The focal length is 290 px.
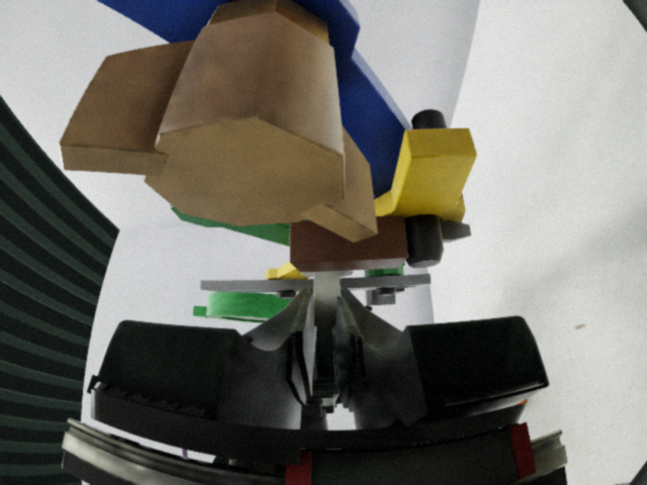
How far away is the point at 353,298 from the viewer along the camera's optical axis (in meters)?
0.12

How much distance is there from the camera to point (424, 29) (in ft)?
0.99

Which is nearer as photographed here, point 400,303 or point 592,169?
point 592,169

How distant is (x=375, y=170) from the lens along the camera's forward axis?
2.90 inches

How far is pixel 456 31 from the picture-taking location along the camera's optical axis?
0.29 m

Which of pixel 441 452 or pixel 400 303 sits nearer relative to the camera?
pixel 441 452

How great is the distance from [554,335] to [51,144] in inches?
37.40

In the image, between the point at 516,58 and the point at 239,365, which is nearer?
the point at 239,365

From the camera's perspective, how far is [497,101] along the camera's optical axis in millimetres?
260

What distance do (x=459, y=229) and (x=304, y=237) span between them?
4.9 centimetres

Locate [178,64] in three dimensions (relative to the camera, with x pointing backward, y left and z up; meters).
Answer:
(-0.025, 0.016, 0.020)

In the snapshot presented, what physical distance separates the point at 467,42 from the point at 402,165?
0.41 m

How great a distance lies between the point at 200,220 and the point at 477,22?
39.6cm

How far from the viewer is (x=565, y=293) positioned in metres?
0.17

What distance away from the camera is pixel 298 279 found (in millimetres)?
192

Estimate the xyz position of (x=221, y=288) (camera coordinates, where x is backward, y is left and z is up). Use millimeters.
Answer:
(-196, 73, -33)

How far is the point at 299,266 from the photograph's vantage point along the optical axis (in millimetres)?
85
